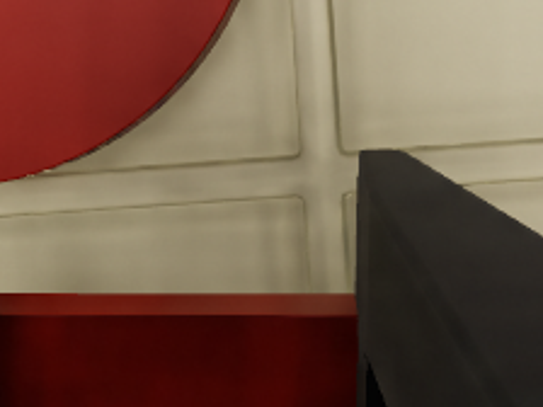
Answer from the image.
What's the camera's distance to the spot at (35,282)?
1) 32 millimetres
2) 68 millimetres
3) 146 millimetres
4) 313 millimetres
3
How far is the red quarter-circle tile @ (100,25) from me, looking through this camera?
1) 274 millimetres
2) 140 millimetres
2
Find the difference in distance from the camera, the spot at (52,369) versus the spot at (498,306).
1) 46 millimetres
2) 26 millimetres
1
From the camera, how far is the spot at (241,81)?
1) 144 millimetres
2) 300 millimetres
1
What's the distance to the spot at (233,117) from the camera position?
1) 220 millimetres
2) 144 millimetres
2
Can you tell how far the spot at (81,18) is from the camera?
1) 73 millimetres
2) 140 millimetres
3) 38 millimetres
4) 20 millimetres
2
